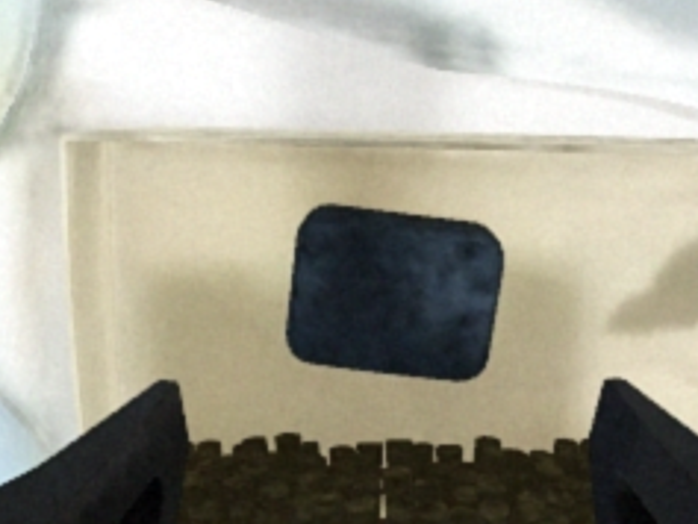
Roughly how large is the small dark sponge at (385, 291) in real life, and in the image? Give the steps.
Physical size ≈ 4.8 cm
Edges: (292, 280), (497, 306)
Apparent size = sqrt((497 - 292)^2 + (306 - 280)^2) = 207 px
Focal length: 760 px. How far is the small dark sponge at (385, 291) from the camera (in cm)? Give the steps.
Distance = focal length * physical size / apparent size = 760 * 4.8 / 207 = 17.6 cm
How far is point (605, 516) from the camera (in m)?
0.10
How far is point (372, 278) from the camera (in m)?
0.17
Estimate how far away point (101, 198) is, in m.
0.19
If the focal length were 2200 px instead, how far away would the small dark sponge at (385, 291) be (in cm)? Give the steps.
Distance = focal length * physical size / apparent size = 2200 * 4.8 / 207 = 51.0 cm
